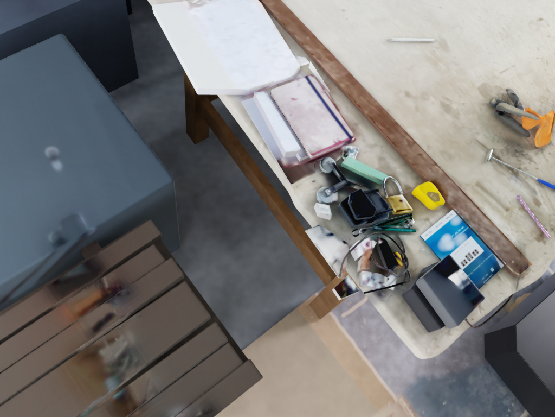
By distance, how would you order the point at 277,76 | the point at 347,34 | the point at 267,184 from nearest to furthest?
the point at 277,76 → the point at 347,34 → the point at 267,184

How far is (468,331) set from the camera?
196.7 cm

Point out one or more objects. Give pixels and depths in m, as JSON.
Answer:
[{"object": "pink notebook", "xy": [302, 99], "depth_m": 1.242}, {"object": "dark boxy electronic equipment", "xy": [451, 302], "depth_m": 1.008}, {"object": "long brown bar", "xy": [495, 243], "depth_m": 1.176}, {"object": "green handled pliers", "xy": [405, 226], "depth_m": 1.171}]

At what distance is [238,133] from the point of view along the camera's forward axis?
2.162m

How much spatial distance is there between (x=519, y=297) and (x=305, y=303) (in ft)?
2.939

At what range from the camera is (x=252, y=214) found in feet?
6.650

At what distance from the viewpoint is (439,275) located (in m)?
1.026

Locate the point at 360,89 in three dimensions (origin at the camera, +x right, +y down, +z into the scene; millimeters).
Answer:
(215, -307, 1293)

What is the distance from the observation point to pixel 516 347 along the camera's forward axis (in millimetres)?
1704

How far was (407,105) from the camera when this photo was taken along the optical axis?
1314 mm

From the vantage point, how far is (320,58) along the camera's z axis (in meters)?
1.313

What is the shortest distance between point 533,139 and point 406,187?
0.404 meters

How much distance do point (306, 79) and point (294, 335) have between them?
0.984 metres

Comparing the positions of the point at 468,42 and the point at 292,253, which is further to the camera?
the point at 292,253

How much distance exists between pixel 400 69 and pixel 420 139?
216mm

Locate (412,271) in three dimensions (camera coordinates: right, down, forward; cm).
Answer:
(30.6, 14.3, 113.5)

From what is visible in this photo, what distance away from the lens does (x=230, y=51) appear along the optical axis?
126.8 cm

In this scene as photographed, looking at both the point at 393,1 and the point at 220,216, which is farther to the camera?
the point at 220,216
